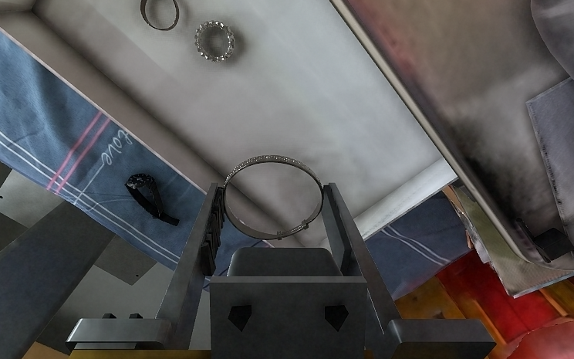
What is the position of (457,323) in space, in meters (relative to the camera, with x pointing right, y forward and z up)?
(0.047, 0.081, -0.040)

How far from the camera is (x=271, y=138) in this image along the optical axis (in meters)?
0.177

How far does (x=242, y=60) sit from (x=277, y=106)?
3.6 cm

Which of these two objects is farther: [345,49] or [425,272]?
[425,272]

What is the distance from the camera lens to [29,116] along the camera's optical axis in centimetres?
34.0

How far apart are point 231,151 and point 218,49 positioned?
6.6 centimetres

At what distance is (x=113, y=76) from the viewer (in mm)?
147

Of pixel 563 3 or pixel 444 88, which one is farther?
pixel 444 88

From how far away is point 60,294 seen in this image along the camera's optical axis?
485mm

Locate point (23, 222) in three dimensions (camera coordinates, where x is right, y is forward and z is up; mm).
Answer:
(-858, 774, -136)

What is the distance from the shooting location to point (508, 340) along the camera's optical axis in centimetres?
68.3

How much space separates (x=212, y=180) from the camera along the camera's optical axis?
176 mm

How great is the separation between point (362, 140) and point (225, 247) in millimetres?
377

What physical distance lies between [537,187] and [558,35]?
0.299 feet

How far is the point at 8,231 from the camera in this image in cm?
126.3

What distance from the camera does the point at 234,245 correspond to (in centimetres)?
48.4

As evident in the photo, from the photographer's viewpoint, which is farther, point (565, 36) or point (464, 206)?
point (464, 206)
